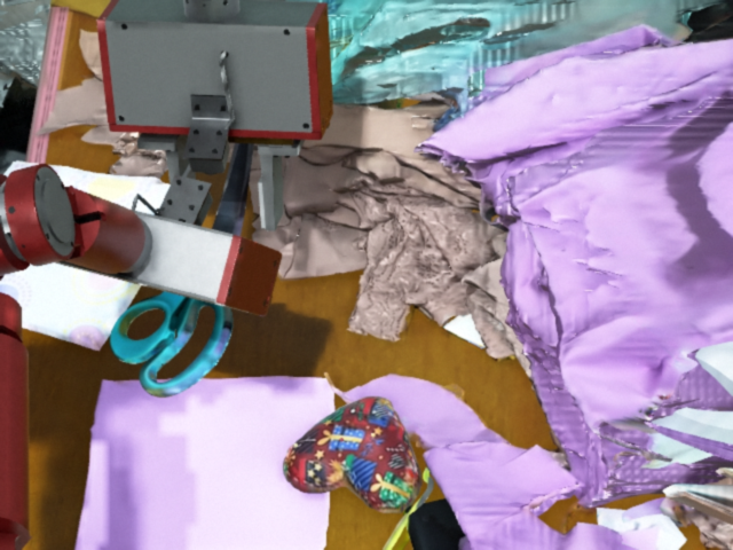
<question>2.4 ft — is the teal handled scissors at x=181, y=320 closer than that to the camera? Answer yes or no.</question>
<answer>no</answer>
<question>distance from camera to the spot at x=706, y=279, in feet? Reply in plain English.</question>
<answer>The depth is 4.7 ft.</answer>
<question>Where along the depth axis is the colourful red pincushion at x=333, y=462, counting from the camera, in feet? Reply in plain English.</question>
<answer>Looks like 5.1 ft.</answer>
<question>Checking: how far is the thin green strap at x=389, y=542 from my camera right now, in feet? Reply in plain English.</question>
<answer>Looks like 5.0 ft.</answer>
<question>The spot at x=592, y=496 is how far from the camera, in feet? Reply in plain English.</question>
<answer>Its depth is about 5.0 ft.</answer>
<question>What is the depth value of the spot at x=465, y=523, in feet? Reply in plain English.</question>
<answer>The spot at x=465, y=523 sits about 4.9 ft away.</answer>
